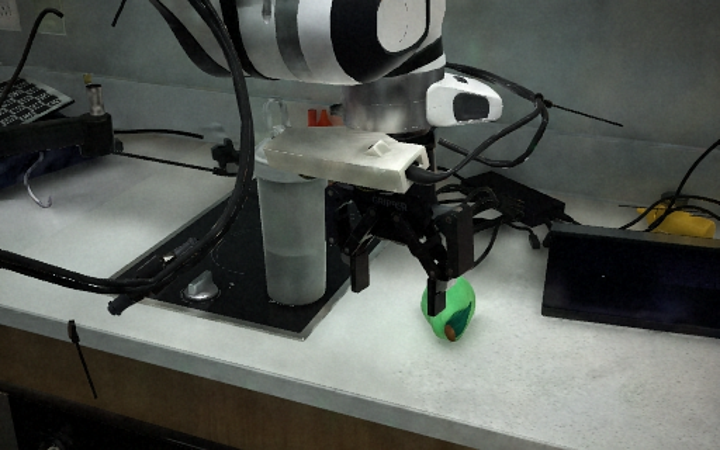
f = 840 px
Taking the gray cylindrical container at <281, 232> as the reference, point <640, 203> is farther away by 32.8 centimeters.
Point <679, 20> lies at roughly 119.6 centimeters from the camera.
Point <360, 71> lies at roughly 57.6 centimeters from the camera.
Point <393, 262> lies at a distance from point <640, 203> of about 43.5 centimeters.
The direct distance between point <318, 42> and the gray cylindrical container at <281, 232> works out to 44.1 centimeters.
